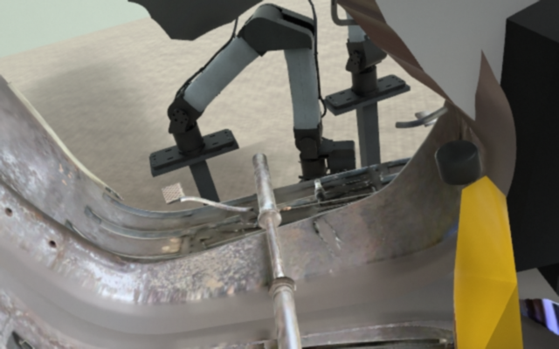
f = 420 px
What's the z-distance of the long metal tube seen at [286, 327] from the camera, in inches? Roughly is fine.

19

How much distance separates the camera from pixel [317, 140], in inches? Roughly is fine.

35

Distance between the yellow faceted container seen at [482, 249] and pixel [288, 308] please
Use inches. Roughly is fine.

9

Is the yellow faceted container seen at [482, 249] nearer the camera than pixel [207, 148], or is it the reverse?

yellow faceted container seen at [482, 249]

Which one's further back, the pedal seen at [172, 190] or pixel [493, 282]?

pedal seen at [172, 190]

